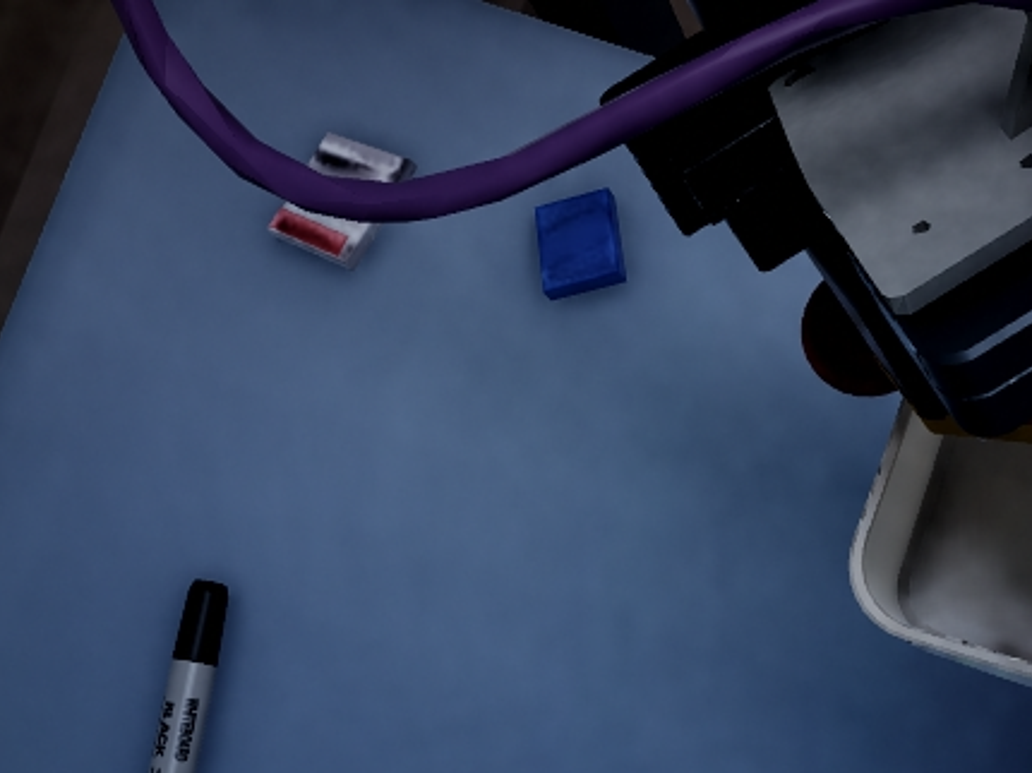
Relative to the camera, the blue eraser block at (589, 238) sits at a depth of 45 inches.
